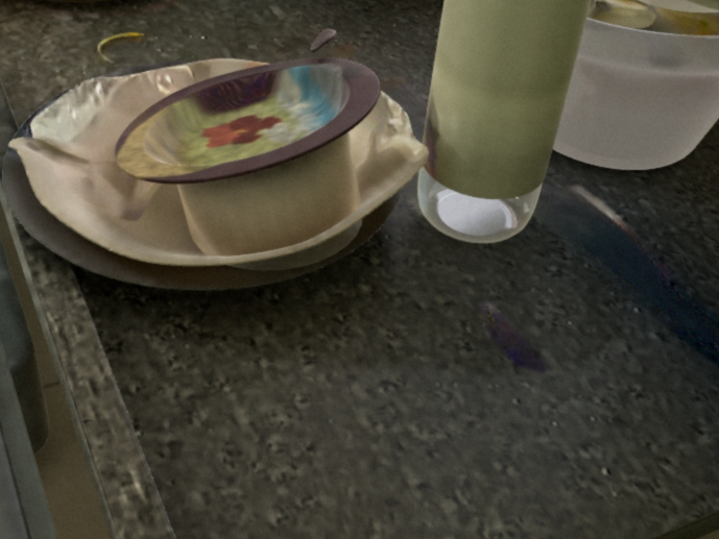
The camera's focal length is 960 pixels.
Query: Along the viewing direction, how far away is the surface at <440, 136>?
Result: 578 mm.
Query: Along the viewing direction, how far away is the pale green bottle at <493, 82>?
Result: 537 mm.
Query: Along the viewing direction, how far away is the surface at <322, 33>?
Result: 630 mm.
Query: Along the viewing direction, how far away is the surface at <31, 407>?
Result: 1387 mm.
